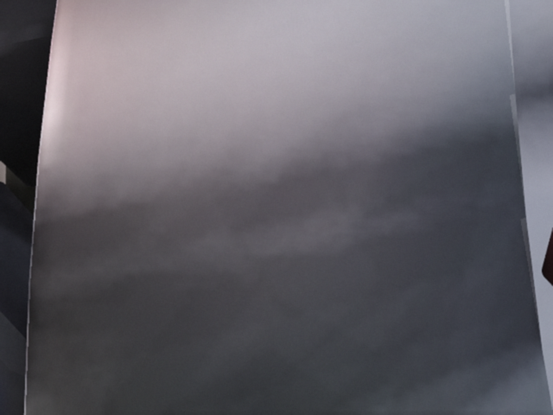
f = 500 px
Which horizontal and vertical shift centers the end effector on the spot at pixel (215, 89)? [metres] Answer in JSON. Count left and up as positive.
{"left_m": 0.008, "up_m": 0.015}

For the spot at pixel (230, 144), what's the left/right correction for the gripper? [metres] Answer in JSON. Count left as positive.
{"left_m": 0.006}

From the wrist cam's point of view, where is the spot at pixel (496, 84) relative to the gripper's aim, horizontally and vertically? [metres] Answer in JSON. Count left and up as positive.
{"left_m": -0.037, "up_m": 0.016}

